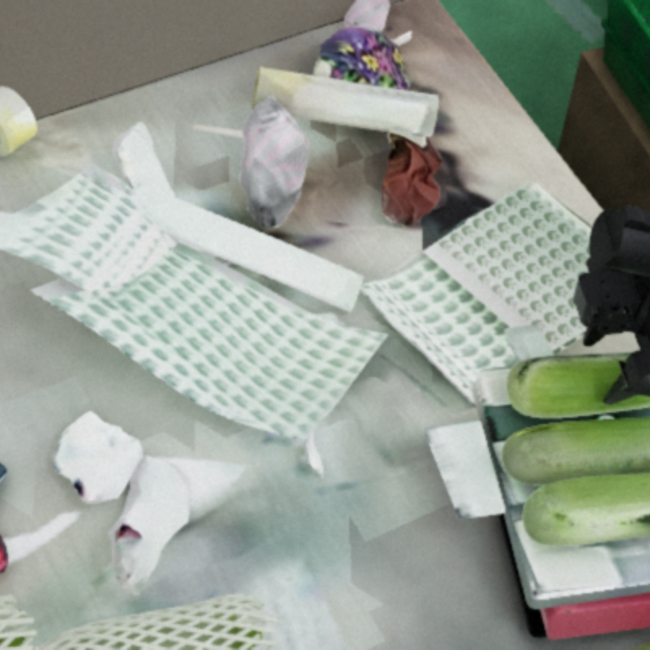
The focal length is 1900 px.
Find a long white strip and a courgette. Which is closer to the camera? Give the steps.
Long white strip: at (283, 257), depth ≈ 219.2 cm
Courgette: at (644, 506), depth ≈ 190.7 cm
Comparison: 190.7 < 219.2
Closer: courgette
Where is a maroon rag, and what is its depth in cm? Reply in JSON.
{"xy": [403, 197], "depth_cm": 233.2}
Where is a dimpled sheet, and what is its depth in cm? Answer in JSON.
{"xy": [189, 314], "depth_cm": 211.6}
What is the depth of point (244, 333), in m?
2.144
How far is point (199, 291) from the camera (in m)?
2.146
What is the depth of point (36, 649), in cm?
172.6
